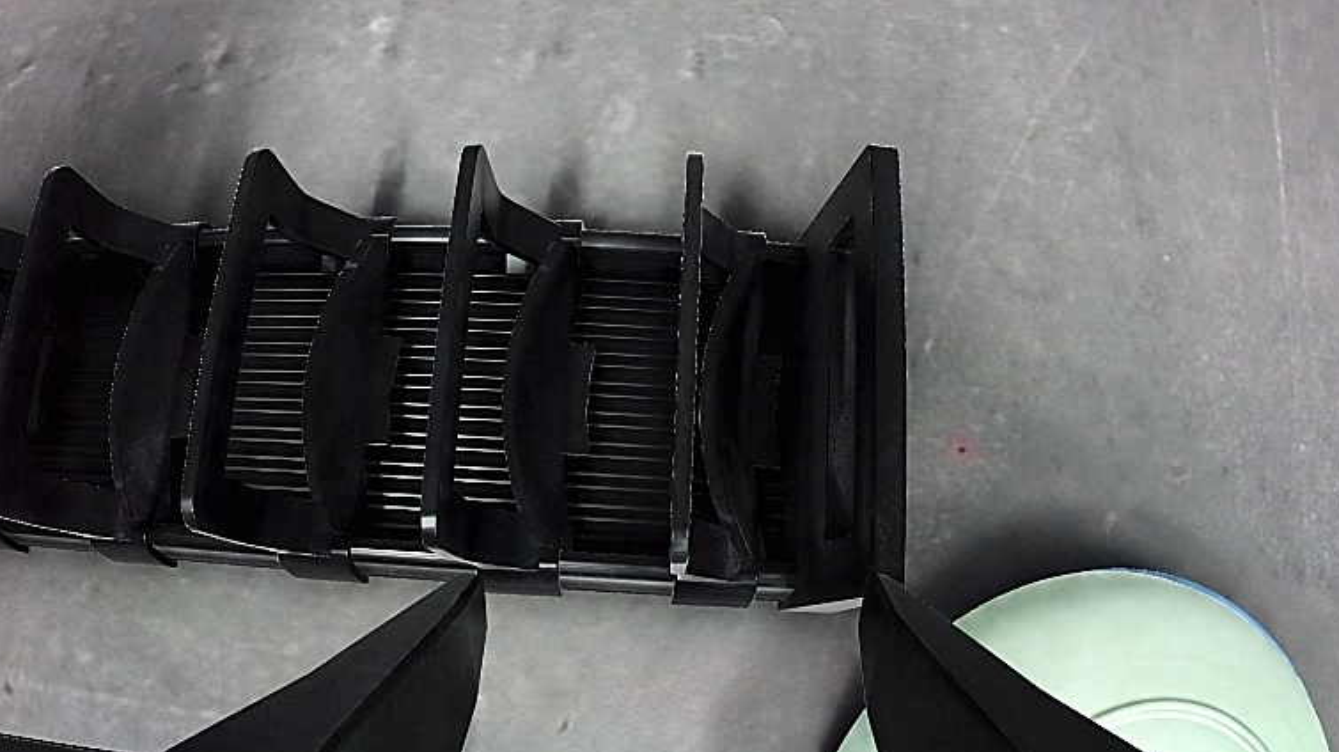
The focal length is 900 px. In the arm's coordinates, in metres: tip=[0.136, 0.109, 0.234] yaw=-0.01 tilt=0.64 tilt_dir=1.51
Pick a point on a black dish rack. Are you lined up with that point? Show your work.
Black dish rack: pixel (731, 419)
Where the gripper would land if it went straight down: (648, 627)
Error right in the image: about 0.022 m
Error up in the image: about 0.060 m
Image right, in the arm's axes = (cos(yaw), sin(yaw)) = (cos(-0.01), sin(-0.01)) = (1.000, -0.010)
Image up, in the arm's axes = (-sin(yaw), cos(yaw)) = (0.010, 1.000)
Move = error right * image right + error up * image up = 0.022 * (1.000, -0.010) + 0.060 * (0.010, 1.000) = (0.023, 0.060) m
Target = tip + move = (0.136, 0.109) + (0.023, 0.060) = (0.159, 0.169) m
Distance to move = sqrt(0.023^2 + 0.060^2) = 0.064 m
Lined up (within 0.02 m)? 0.064 >= 0.02, so no
